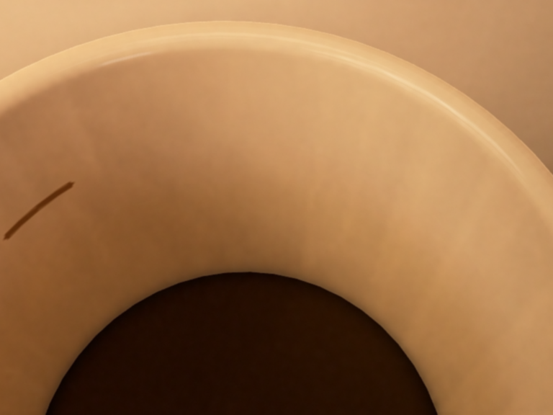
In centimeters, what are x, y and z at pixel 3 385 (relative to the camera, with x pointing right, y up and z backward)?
(-4.2, -2.7, -11.0)

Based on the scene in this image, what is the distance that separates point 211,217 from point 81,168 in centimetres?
3.0

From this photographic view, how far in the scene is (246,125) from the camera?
0.100 metres

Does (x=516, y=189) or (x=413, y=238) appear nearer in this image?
(x=516, y=189)

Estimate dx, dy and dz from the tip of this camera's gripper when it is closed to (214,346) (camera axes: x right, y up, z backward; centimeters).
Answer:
(-0.5, -0.3, -3.1)

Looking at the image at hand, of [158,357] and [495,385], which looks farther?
[158,357]

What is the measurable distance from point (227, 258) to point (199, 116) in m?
0.044

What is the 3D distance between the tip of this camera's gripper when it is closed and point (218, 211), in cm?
2.9

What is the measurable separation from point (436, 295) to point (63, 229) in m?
0.057

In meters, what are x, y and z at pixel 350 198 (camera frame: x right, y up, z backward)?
(0.011, 0.001, -0.109)

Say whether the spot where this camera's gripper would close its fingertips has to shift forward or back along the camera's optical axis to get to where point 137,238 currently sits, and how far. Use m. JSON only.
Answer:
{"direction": "forward", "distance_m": 0.018}

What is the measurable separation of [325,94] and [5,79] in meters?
0.038

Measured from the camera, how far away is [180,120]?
98mm

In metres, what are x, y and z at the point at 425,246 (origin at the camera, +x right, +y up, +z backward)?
(0.022, -0.006, -0.104)

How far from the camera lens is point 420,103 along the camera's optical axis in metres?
0.083

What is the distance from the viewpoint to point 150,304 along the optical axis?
0.138 m

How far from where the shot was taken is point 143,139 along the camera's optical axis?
0.100 m

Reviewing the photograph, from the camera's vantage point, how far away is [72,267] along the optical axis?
11.4 cm

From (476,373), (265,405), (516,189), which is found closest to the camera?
(516,189)

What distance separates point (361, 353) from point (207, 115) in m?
0.059

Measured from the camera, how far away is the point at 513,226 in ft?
0.267

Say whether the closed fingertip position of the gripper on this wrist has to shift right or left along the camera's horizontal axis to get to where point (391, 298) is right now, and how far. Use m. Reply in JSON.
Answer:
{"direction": "right", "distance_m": 0.026}

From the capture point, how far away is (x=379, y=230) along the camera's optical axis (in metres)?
0.111

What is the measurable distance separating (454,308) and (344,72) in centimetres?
4.1

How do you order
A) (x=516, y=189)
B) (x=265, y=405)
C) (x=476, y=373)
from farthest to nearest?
1. (x=265, y=405)
2. (x=476, y=373)
3. (x=516, y=189)

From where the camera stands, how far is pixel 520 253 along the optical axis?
0.268 ft
